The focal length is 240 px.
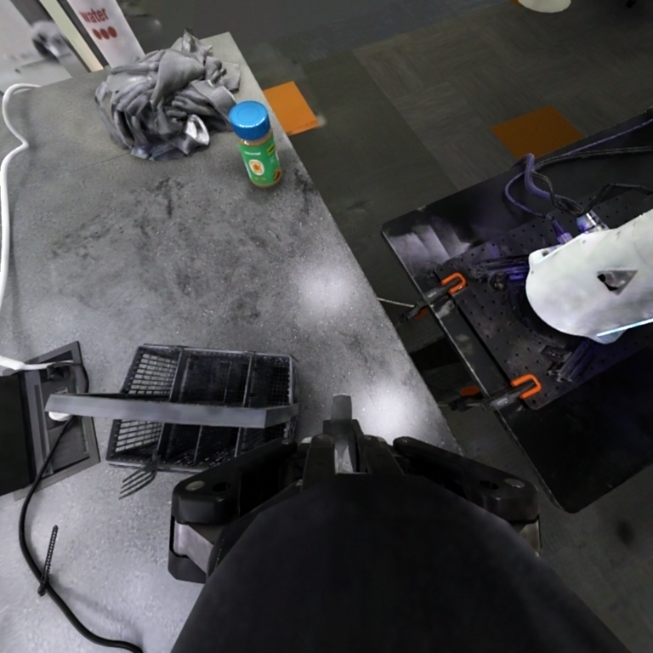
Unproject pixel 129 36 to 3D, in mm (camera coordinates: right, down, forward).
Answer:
(-474, -698, 571)

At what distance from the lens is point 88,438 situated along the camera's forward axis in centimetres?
40.4

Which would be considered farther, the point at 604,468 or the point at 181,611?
the point at 604,468

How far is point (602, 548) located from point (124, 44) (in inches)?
101.57

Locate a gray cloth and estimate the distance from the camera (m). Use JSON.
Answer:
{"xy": [175, 105], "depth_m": 0.528}

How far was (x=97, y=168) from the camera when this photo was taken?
1.873 feet

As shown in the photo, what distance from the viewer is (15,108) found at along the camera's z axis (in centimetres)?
63.6

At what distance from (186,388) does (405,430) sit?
354 millimetres

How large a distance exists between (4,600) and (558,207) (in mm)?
1095

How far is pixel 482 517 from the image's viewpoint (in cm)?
4.2

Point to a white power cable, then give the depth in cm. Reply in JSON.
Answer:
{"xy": [6, 251], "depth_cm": 50.1}

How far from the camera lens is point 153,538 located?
366mm

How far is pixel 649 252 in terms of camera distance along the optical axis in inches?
10.56

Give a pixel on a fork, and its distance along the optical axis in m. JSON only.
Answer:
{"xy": [156, 460], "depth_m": 0.265}

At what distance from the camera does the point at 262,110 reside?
43.6 cm

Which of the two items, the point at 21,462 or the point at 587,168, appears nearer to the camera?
the point at 21,462

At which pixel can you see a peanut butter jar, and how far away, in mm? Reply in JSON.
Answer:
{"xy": [261, 161], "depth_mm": 485}

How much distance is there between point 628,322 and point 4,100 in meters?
1.406

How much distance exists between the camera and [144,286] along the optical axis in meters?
0.484

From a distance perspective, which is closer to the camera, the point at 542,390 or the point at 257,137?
the point at 542,390

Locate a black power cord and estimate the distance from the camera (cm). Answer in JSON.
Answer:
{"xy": [103, 643], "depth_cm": 31.8}

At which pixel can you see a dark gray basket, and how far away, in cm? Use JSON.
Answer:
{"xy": [188, 415], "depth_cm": 21.0}

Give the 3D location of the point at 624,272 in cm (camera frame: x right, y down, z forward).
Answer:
(36.9, -6.7, 29.4)
